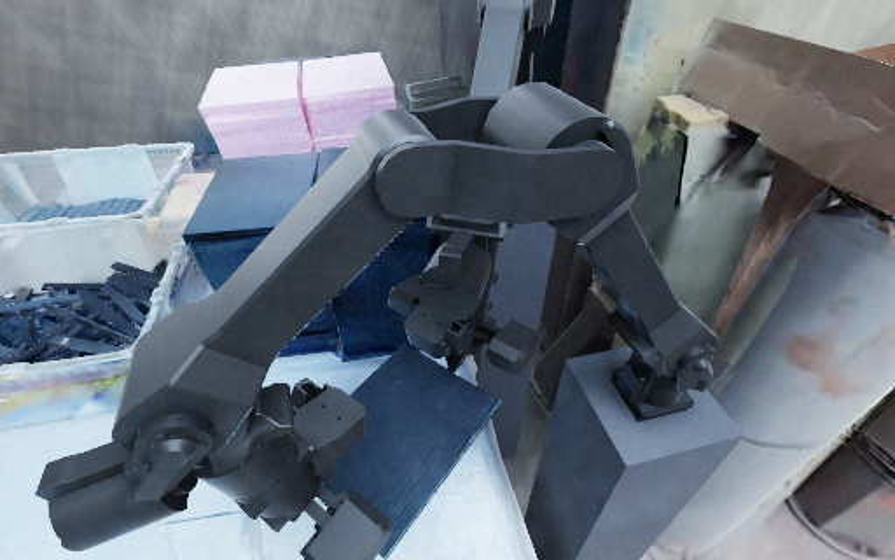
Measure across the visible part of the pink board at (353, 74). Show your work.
Physical span ≈ 15.7 cm
Edge pixels: (302, 81), (386, 70)
Span in the image = √((386 − 302)² + (81 − 70)²) = 85 px
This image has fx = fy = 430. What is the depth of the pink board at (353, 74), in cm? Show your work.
Distance from the camera = focal length × physical span ÷ span in the image = 430 × 15.7 ÷ 85 = 79.4 cm
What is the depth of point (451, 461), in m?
0.46
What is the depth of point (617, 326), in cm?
39.7
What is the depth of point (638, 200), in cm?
87.0
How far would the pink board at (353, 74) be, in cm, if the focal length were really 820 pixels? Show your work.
Distance from the camera = focal length × physical span ÷ span in the image = 820 × 15.7 ÷ 85 = 151.5 cm
